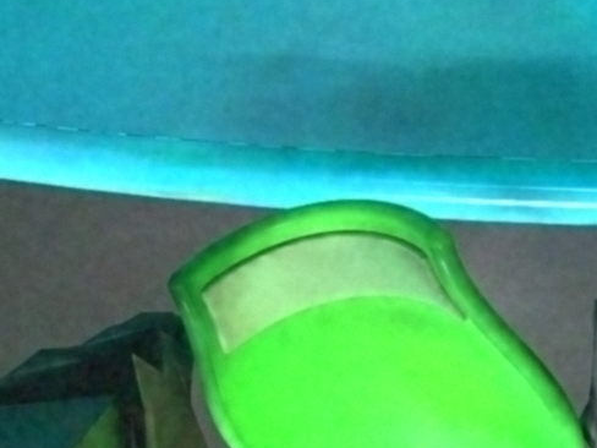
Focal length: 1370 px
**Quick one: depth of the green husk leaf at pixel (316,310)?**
13 centimetres.

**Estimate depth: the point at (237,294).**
12 centimetres.

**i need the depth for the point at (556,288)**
34 centimetres.

